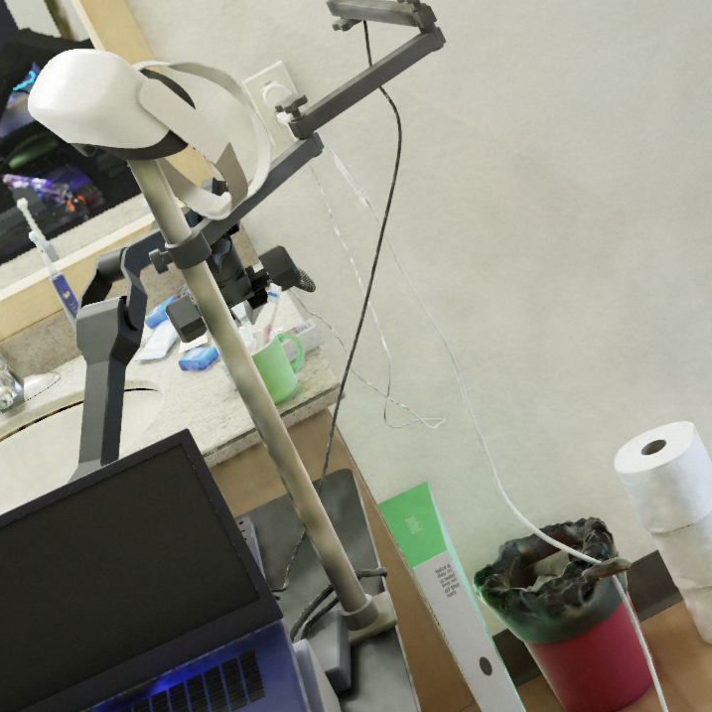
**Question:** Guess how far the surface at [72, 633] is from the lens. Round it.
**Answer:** About 326 centimeters

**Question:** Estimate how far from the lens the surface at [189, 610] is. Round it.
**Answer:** About 327 centimeters

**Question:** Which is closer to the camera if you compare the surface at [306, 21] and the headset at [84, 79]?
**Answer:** The headset at [84, 79]

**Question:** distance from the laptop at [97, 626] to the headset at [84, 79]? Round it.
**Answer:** About 59 centimeters

